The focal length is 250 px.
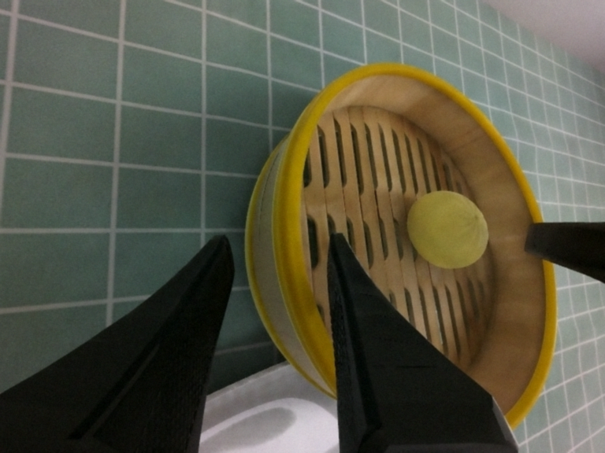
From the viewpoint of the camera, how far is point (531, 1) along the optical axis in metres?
0.336

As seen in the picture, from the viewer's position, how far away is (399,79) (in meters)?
0.165

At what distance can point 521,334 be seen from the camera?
0.177m

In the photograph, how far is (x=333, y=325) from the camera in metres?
0.085

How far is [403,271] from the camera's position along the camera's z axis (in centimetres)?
17.2

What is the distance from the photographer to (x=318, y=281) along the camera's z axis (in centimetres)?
14.2

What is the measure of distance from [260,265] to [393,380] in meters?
0.095

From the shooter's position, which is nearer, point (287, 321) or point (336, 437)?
point (287, 321)

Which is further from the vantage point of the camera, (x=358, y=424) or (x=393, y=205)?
(x=393, y=205)

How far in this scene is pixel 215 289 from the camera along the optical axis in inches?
3.36

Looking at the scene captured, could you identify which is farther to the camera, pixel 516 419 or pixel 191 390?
pixel 516 419

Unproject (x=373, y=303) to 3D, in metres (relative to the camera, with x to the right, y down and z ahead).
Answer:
(0.018, 0.020, 0.064)

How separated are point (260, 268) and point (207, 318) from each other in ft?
0.171

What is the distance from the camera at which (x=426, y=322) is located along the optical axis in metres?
0.173

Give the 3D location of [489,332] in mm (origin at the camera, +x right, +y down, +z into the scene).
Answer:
(147, 83, 195)

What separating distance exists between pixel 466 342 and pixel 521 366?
0.103 feet

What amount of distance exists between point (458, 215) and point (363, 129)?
88 millimetres

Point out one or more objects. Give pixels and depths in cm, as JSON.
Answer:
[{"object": "yellow bun", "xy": [451, 233], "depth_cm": 14.9}]
